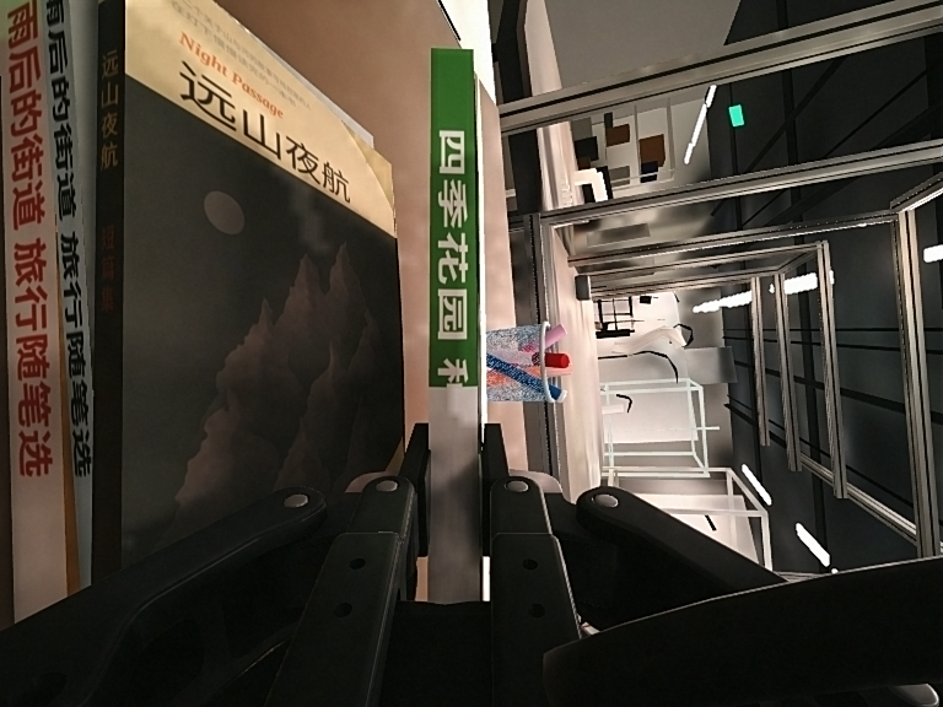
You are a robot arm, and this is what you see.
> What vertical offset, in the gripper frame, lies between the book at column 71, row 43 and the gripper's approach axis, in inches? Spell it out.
five inches up
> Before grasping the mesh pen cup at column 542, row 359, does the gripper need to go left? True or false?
false
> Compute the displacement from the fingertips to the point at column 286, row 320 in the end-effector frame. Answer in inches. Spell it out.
three inches left, one inch up and two inches forward
